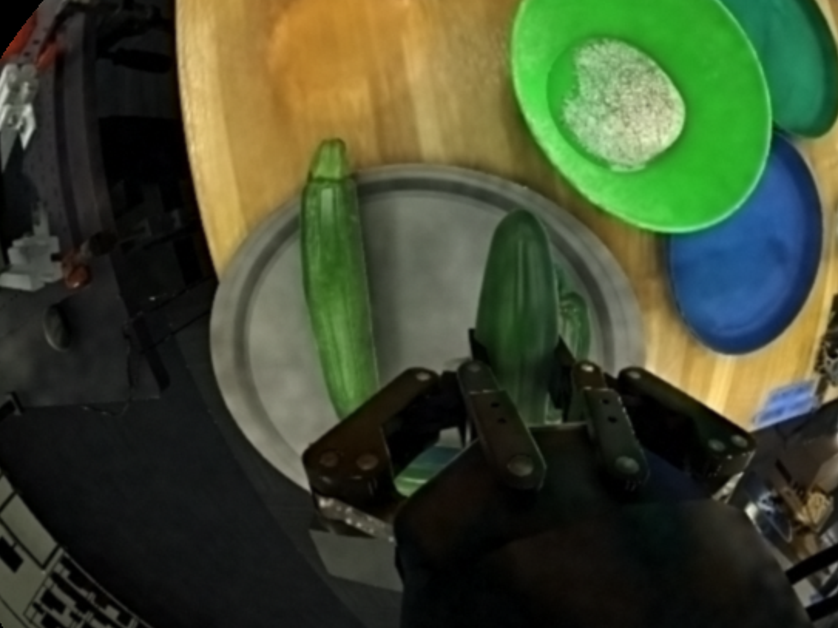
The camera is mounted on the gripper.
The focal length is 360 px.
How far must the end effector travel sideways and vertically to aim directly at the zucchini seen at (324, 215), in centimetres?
9.9 left, 6.2 up
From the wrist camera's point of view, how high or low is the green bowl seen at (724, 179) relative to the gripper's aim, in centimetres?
9.8 up
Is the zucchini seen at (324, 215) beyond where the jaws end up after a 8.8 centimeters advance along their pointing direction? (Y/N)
N
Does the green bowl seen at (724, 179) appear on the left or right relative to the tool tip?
right
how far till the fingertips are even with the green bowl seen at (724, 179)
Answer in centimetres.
2.5
